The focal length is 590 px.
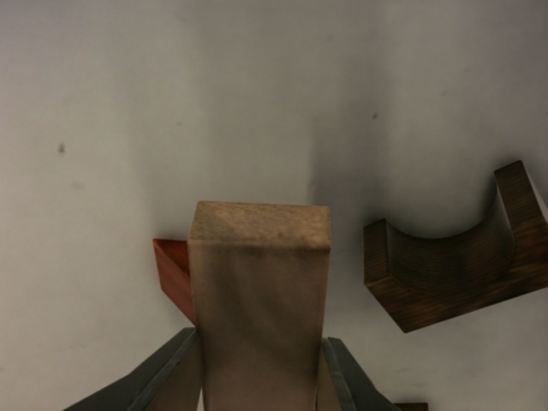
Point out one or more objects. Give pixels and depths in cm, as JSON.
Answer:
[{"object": "long light wooden block", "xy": [247, 303], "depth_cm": 13.3}, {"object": "dark brown wooden block", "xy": [419, 265], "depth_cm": 20.8}]

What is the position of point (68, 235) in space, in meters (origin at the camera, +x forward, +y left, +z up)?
(0.241, 0.084, -0.012)

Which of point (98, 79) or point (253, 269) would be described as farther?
point (98, 79)

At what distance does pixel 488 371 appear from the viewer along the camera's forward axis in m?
0.27

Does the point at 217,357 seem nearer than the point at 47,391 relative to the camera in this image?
Yes

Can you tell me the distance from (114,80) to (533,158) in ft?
0.46

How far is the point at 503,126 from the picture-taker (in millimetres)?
188

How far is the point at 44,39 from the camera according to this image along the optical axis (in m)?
0.19

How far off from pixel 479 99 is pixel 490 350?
12.6cm

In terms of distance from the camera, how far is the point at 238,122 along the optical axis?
0.650 feet

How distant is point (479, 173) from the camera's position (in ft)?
0.66

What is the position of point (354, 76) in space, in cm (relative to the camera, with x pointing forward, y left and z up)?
(18.3, -2.5, 4.0)

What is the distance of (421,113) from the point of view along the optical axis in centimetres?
18.9

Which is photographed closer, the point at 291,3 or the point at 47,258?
the point at 291,3

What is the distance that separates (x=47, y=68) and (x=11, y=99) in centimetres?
2.0

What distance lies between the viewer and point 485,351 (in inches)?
10.21

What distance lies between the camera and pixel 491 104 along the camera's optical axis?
18.4cm

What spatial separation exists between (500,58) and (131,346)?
208 mm
